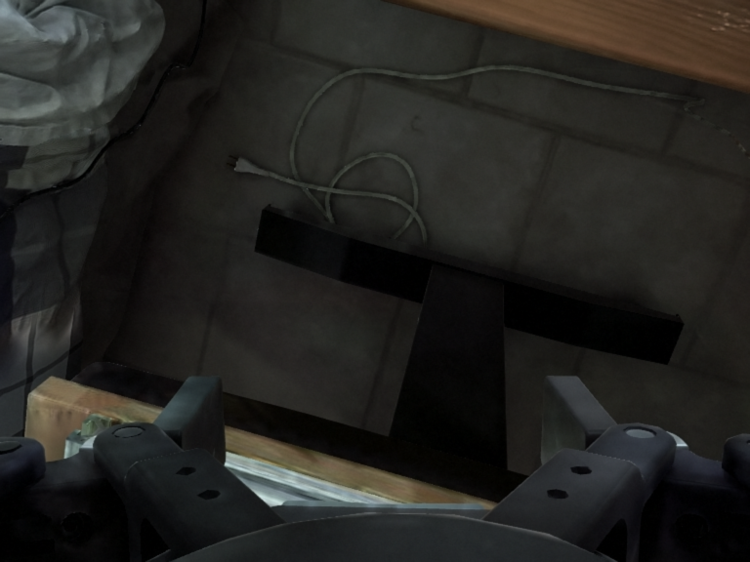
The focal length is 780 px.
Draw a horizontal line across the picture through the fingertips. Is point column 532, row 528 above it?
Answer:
No.
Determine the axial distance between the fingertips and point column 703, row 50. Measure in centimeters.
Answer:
Approximately 34.1 cm.
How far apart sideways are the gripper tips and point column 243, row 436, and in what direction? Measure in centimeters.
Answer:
9.7 cm left.
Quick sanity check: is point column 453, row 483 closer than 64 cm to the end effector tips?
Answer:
Yes.
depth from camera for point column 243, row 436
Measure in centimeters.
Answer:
Approximately 56.3 cm.
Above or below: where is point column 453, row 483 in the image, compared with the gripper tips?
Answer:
Below.
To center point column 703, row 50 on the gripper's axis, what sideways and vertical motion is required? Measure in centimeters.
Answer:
21.1 cm right; 12.4 cm up.
